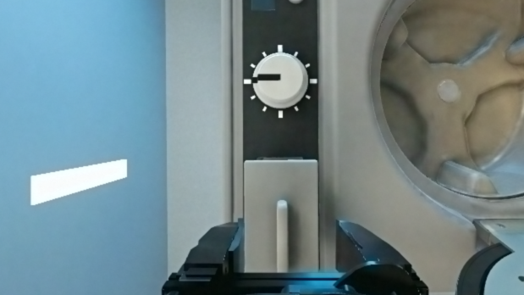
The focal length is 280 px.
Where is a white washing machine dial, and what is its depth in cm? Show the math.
Pixel: (279, 89)
Edges: (260, 100), (299, 61)
Apparent span = sqrt((299 - 260)^2 + (100 - 61)^2) = 55 px
Actual span ≈ 5.0 cm
Depth = focal length * actual span / apparent span = 280 * 5.0 / 55 = 25.5 cm
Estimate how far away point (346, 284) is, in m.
0.093
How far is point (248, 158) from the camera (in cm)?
25.1
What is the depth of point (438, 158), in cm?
34.6
